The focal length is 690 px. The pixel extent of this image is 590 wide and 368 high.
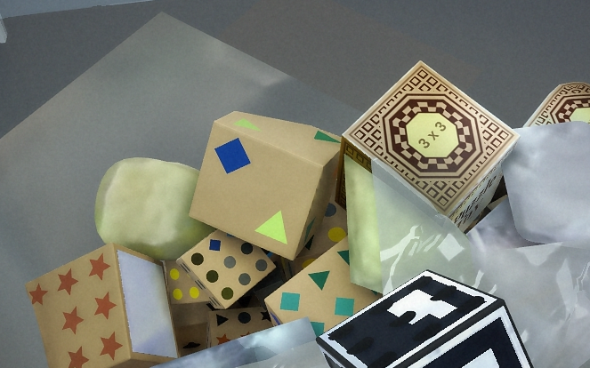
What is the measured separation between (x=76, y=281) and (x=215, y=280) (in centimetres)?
7.0

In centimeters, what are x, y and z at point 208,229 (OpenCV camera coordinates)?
(-4.7, 2.5, 37.2)

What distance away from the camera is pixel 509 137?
33.6 cm

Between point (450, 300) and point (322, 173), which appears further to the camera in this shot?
point (322, 173)

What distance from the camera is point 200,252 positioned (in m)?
0.358

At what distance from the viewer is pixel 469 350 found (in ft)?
0.761

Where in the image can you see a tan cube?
(262, 199)

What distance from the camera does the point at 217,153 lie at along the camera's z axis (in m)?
0.347

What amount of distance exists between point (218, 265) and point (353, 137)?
0.098 meters

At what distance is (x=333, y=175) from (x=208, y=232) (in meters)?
0.074

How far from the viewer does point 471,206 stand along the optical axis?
34.7cm

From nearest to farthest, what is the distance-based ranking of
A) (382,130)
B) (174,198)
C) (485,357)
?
(485,357)
(382,130)
(174,198)

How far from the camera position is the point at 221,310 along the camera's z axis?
0.415 metres

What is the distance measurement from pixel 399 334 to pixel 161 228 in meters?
0.175

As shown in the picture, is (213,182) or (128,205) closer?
(213,182)

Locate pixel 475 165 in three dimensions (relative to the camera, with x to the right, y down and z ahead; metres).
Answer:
(0.086, -0.009, 0.328)

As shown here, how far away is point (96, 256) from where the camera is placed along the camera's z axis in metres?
0.348

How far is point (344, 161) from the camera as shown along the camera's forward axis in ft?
1.110
